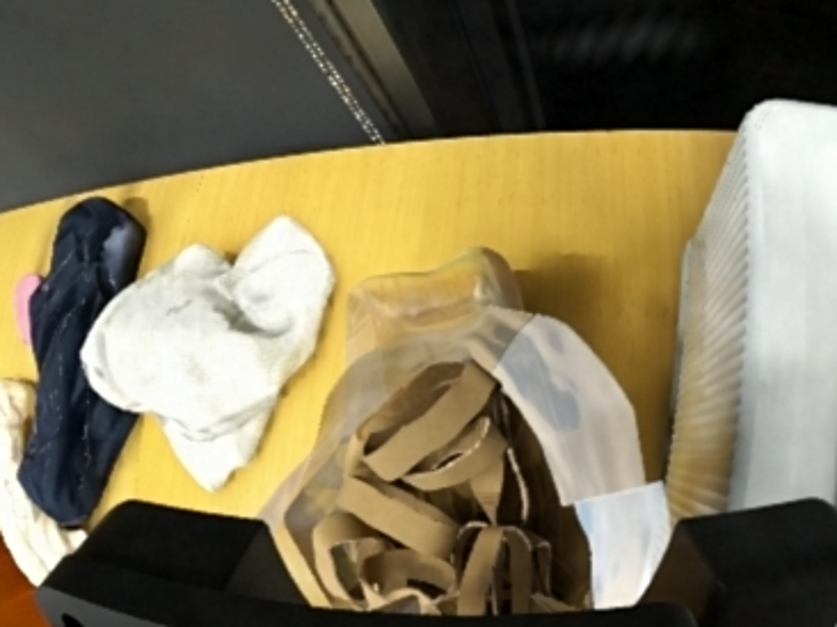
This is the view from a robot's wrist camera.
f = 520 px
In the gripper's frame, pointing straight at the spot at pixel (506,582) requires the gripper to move down.
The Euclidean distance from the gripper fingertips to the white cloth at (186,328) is 32.1 centimeters.
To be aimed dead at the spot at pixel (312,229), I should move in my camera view up.
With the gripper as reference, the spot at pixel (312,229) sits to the left.
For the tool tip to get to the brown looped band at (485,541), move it 0.4 centimeters right, 0.5 centimeters up and 2.5 centimeters forward.
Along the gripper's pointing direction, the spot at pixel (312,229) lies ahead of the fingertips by 31.7 centimeters.
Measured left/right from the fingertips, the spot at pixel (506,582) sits 1.2 centimeters right.
